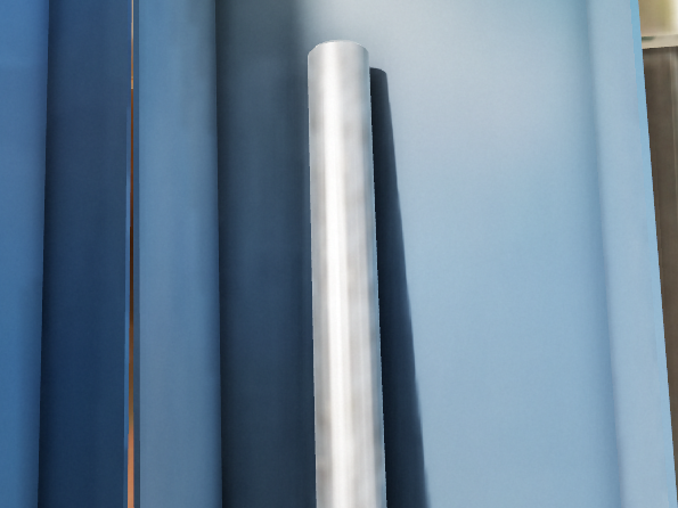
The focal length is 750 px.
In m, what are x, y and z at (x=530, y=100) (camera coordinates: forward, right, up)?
(0.164, 0.041, 0.033)

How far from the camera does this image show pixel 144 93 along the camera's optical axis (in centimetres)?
13.7

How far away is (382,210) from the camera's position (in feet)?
0.550

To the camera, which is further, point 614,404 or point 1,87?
point 614,404

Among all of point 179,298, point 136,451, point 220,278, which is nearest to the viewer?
point 136,451

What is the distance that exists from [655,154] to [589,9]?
3.5 cm

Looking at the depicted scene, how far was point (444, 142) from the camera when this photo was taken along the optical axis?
16.6 cm

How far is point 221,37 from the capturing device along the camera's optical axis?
179 mm

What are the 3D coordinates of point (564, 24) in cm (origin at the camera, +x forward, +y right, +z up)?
(16.4, 4.9, 5.0)

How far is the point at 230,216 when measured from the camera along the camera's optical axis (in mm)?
174

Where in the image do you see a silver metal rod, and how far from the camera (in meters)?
(359,455), 0.140 meters

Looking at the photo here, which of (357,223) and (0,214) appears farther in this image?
(357,223)

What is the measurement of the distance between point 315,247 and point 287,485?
0.055 metres

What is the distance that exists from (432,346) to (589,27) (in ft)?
0.248

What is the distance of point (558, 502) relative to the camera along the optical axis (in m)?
0.155

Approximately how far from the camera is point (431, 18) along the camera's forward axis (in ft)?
0.557

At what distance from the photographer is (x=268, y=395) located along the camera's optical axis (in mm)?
168
